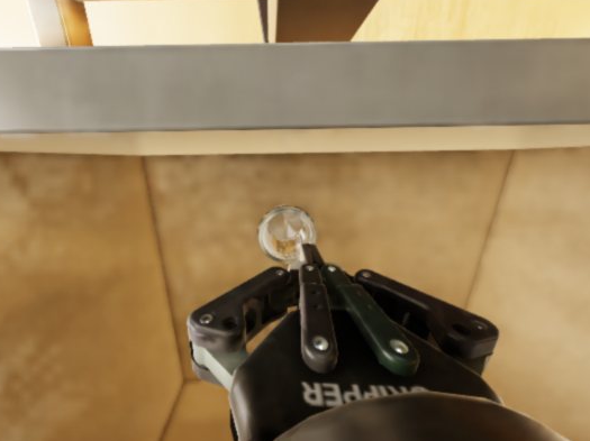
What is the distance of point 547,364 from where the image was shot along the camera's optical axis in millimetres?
340

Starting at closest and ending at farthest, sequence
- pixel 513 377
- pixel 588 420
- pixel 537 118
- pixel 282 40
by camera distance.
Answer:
pixel 537 118 < pixel 282 40 < pixel 588 420 < pixel 513 377

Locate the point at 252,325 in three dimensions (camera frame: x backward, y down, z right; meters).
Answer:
(-0.102, 0.053, -0.023)

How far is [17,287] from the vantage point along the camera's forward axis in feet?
0.47

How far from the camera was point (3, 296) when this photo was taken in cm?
13.5

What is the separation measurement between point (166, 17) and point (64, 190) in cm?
69.9

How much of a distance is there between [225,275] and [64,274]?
0.23m

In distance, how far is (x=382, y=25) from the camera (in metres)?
0.65

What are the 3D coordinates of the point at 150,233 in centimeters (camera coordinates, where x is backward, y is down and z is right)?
(-32.6, 2.2, -25.1)

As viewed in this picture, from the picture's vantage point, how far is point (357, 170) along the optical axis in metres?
0.36

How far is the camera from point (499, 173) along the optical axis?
15.25 inches

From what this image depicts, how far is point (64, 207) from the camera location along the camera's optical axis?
183mm

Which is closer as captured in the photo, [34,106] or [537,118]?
[34,106]

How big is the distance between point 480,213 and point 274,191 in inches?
14.21

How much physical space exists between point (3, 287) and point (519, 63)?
31.4cm

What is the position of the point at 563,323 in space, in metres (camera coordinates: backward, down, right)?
(-0.324, 0.138, 0.352)

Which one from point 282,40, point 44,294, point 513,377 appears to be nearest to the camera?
point 44,294

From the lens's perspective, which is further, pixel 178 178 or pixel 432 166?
pixel 432 166

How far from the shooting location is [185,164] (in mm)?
318

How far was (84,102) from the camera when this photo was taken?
0.06m

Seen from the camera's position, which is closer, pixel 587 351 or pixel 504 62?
pixel 504 62

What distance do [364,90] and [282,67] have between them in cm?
2.5

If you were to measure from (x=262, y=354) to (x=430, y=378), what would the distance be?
5.3cm
